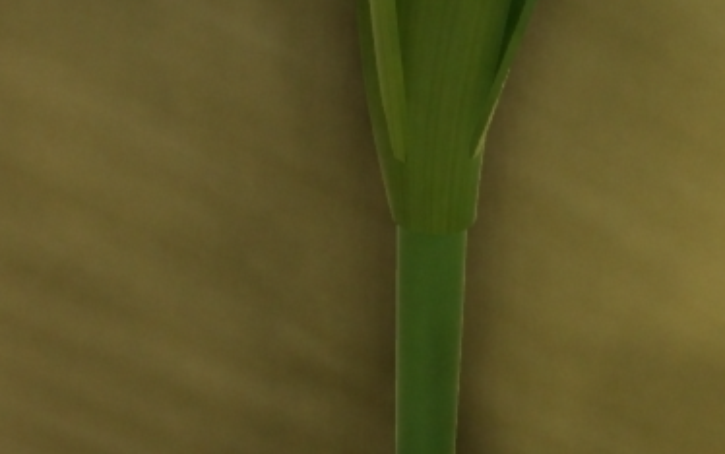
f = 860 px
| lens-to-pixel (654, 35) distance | 7.3 cm |
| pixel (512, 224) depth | 8.0 cm |
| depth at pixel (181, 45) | 7.4 cm |
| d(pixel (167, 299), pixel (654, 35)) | 5.1 cm |
